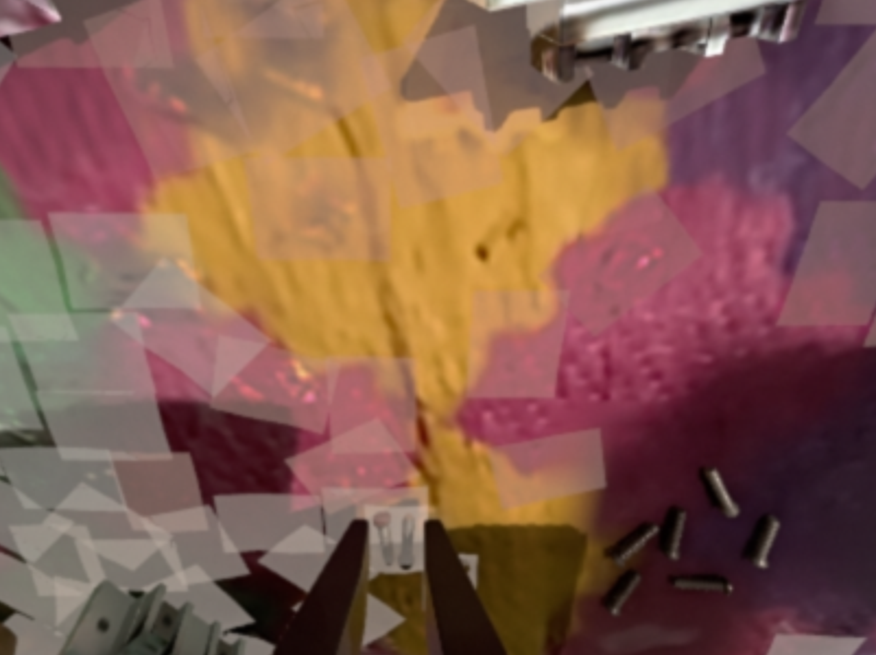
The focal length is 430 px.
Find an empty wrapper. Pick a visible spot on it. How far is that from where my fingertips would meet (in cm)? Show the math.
Where the fingertips would meet: pixel (392, 534), depth ≈ 10.8 cm
Empty wrapper: pixel (164, 300), depth ≈ 9.3 cm
Forward = object depth - fingertip depth = 9.3 - 10.8 = -1.5 cm
Right of the fingertips ≈ -4.8 cm
Down from the fingertips ≈ -5.9 cm
Distance = sqrt(forward^2 + right^2 + down^2) = sqrt((-1.5)^2 + (-4.8)^2 + (-5.9)^2) = 7.8 cm
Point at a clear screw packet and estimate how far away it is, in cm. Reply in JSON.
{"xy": [394, 542], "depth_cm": 10.3}
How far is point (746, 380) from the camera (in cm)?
10.3
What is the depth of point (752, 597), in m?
0.13
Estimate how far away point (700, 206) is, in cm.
8.8
